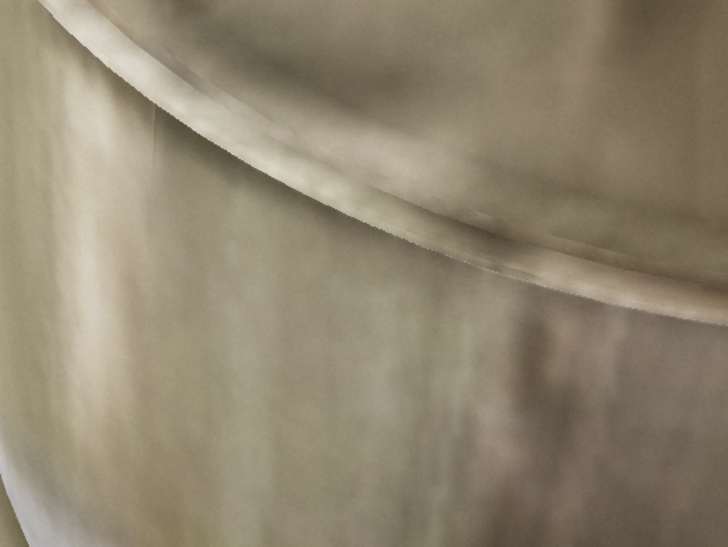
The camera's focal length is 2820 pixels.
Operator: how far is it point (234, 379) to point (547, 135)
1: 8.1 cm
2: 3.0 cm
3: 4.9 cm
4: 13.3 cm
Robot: 3
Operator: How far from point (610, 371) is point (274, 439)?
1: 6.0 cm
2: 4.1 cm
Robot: 2
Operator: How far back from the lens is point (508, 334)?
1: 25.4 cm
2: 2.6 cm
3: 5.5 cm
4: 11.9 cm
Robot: 1
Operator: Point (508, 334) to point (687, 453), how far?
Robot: 2.1 cm
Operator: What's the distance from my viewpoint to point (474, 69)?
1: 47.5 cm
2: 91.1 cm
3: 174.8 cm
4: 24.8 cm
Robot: 4
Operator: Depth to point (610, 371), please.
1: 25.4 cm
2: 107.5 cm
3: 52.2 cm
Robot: 1
